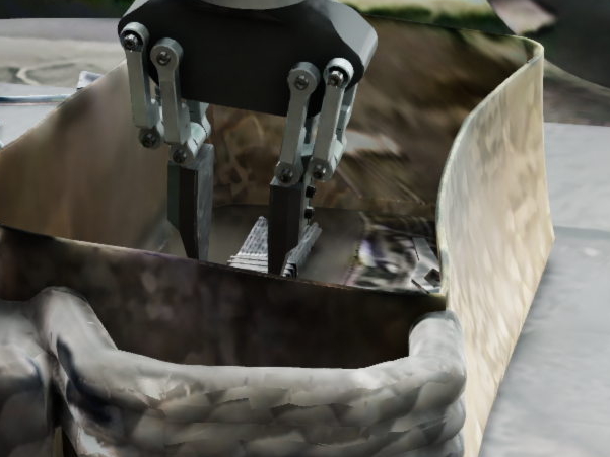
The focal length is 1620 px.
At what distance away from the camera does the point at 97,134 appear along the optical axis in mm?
656

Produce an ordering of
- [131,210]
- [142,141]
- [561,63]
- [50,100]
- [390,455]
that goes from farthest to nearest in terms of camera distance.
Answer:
[561,63] → [50,100] → [131,210] → [142,141] → [390,455]

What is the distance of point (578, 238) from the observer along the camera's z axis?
76.5 cm

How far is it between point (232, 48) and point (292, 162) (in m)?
0.048

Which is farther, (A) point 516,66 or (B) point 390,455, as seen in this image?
(A) point 516,66

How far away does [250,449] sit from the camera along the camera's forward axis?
0.468 metres

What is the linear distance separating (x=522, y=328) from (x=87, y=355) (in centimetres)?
25.3

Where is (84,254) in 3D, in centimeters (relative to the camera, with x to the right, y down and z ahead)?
(-7.0, 0.8, 51.7)

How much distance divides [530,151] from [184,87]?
0.177 metres

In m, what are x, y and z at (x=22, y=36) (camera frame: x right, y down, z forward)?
(-0.213, -0.145, 1.221)

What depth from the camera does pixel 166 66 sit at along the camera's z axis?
1.940ft

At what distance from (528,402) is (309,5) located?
0.175 meters

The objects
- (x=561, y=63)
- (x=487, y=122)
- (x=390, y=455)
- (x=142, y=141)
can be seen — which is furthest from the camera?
(x=561, y=63)

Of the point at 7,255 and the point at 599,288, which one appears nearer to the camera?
the point at 7,255

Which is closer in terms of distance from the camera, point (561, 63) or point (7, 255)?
point (7, 255)

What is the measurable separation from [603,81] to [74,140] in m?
0.472

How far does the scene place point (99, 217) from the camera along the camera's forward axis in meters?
0.671

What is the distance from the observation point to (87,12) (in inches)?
53.07

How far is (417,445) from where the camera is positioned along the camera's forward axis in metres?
0.474

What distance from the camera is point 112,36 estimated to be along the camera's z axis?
4.021 ft

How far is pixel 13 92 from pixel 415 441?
0.562 meters

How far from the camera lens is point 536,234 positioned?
0.708 m

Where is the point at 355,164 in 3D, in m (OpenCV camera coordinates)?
(0.024, -0.031, 0.776)
